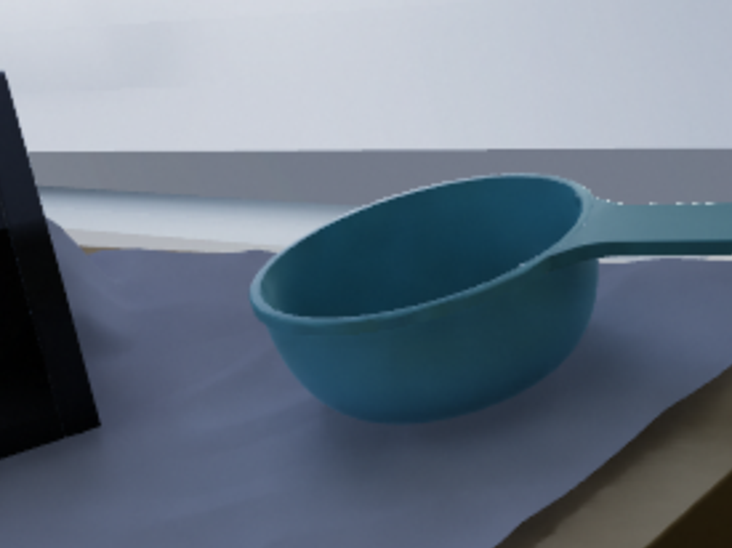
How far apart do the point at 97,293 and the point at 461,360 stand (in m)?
0.148

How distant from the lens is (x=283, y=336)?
0.453 m

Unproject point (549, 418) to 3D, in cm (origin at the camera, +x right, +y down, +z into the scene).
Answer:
(3.5, 2.8, 44.1)

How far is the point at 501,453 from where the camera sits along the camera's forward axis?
1.423ft

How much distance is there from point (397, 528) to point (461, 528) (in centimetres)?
1.3

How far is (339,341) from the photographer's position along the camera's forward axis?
44.1 centimetres

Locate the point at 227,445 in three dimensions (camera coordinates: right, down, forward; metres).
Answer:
(-0.028, 0.035, 0.474)

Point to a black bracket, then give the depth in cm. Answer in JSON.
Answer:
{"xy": [11, 349], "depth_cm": 51.4}

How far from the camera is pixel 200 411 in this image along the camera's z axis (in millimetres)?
493

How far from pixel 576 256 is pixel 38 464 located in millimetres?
130

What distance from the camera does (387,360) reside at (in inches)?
17.26

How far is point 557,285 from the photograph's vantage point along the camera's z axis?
44.3cm

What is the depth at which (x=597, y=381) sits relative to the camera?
45.3 centimetres

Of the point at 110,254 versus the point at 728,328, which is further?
the point at 110,254

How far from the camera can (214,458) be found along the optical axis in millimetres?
470

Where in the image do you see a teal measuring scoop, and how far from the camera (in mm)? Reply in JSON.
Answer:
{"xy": [520, 288], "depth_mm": 437}

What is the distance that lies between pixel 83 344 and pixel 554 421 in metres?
0.143
